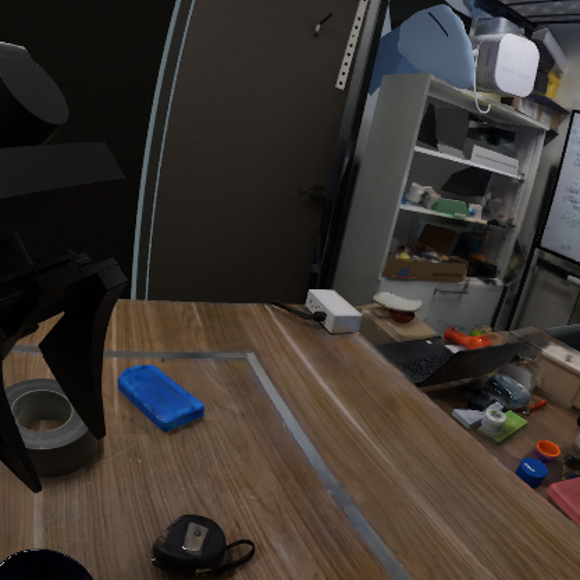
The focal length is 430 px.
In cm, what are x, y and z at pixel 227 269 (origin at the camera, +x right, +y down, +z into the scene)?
(-31.9, -10.3, 219.2)

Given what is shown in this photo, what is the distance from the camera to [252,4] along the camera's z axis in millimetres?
1669

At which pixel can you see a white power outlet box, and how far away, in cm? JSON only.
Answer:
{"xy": [342, 312], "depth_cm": 92.4}

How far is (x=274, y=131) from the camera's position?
1.981 m

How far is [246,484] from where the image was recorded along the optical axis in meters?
0.496

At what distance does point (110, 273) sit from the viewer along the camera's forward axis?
0.781 feet

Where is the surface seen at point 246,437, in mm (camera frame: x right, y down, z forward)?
(-63, 205, 578)

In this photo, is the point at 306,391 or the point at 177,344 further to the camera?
the point at 177,344

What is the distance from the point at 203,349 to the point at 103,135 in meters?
1.395

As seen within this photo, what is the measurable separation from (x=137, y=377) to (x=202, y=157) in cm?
149.8

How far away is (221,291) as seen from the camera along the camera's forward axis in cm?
223.2

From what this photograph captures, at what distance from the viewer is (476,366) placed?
3.167 feet

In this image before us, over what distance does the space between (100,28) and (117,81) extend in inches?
10.00

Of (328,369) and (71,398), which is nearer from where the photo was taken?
(71,398)

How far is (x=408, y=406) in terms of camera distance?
70.5cm

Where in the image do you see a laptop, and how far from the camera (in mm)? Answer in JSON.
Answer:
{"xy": [431, 358], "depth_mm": 1100}

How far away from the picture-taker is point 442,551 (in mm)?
421

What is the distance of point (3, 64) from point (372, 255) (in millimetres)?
2002

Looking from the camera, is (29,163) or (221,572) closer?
(29,163)
